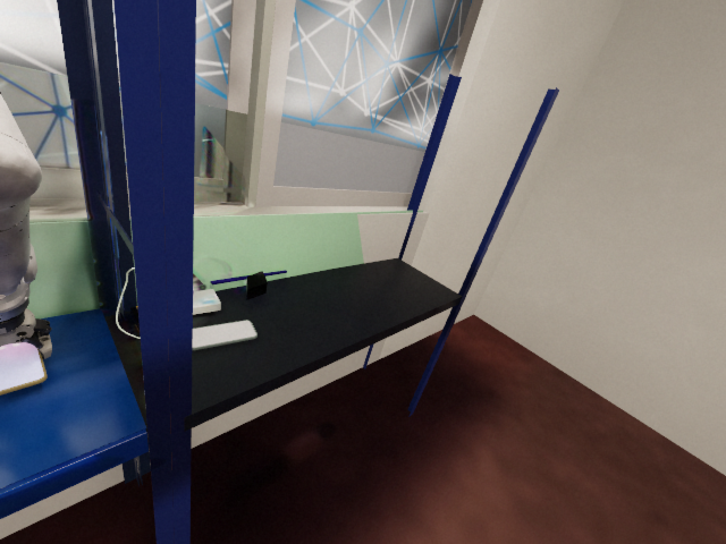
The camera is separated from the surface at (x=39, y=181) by 274 mm.
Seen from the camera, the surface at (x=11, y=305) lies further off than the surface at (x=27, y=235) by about 105 mm.
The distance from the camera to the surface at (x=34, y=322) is 552 mm.
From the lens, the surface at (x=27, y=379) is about 556 mm away.
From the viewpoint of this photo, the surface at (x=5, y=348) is 598 mm away.
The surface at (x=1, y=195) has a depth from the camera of 260 mm.
